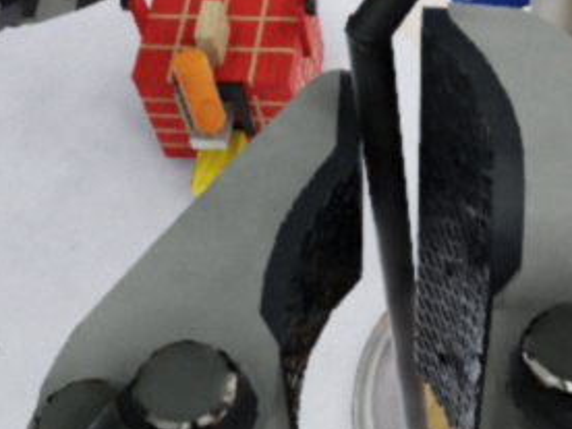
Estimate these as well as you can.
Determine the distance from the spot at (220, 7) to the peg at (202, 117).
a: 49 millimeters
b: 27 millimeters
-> a
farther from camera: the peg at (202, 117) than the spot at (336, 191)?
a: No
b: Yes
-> b
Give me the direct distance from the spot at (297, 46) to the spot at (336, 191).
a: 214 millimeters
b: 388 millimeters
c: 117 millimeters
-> b
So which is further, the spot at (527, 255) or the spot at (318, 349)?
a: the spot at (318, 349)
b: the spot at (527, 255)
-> a
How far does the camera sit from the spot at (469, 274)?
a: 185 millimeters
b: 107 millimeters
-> b
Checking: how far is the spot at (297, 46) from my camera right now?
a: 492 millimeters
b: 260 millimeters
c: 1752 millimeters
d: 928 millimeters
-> a
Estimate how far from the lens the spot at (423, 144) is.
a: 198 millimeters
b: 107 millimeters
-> b
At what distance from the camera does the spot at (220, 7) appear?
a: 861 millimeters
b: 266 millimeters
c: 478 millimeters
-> c
